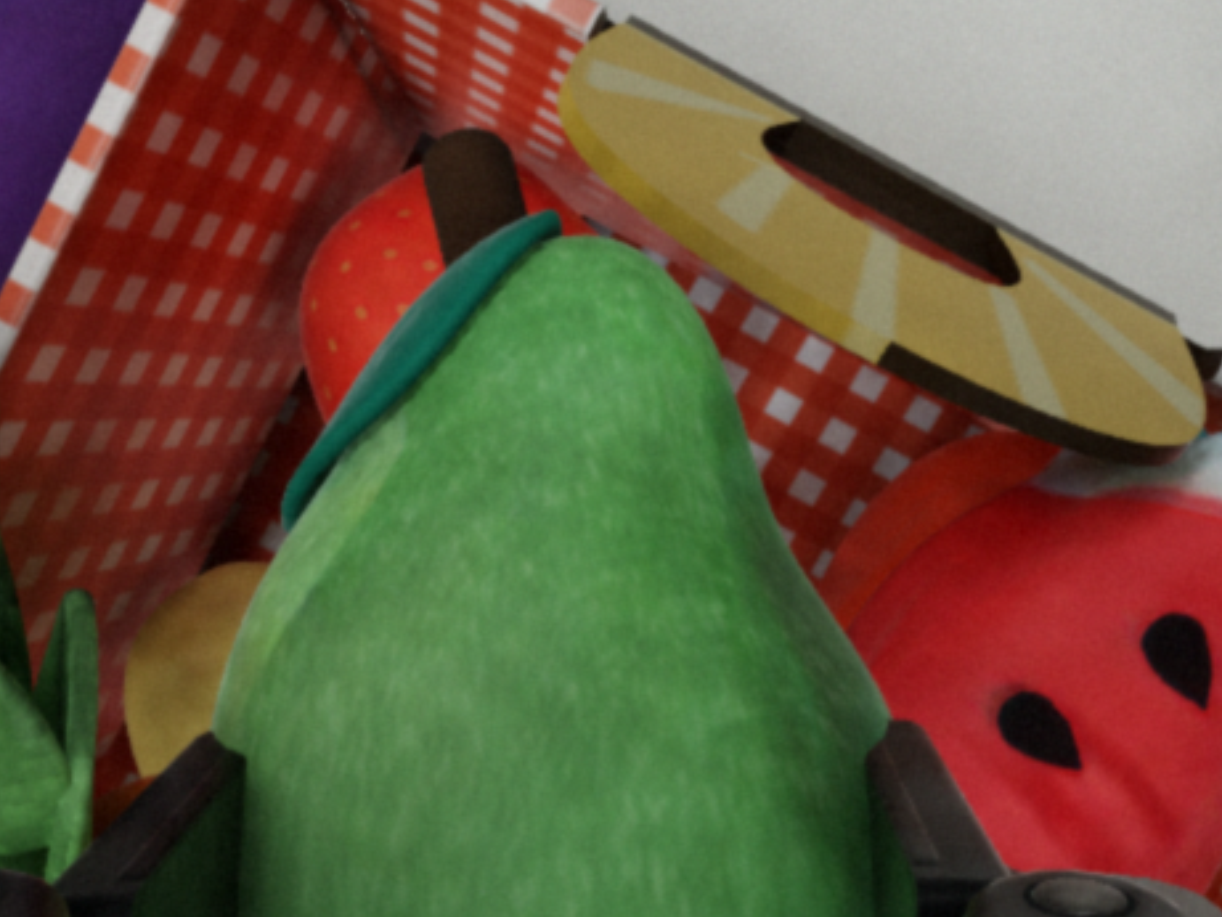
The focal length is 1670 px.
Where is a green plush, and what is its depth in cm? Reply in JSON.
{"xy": [512, 701], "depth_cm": 11.5}
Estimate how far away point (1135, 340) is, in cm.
18.9
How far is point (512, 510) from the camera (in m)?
0.122
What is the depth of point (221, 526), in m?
0.299
